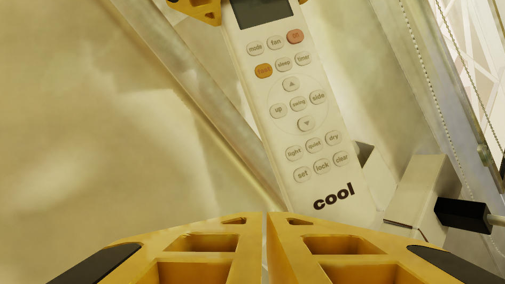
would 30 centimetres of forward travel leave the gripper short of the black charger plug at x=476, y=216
No

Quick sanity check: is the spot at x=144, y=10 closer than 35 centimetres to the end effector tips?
Yes

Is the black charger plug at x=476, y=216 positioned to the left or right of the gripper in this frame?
The answer is right.

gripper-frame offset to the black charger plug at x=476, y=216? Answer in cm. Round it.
Go 25 centimetres to the right, 13 centimetres down and 20 centimetres forward.

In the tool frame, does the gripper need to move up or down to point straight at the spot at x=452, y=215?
For pointing at the spot at x=452, y=215, the required vertical shift in gripper coordinates is down.

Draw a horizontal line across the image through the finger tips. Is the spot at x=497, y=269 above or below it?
The spot at x=497, y=269 appears below the finger tips in the image.

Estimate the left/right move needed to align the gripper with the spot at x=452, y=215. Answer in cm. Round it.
Estimate: 23 centimetres to the right.

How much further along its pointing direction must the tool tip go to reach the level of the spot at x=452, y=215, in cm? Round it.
Around 22 centimetres forward.

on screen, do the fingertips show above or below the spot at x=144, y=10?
The fingertips appear below the spot at x=144, y=10 in the picture.

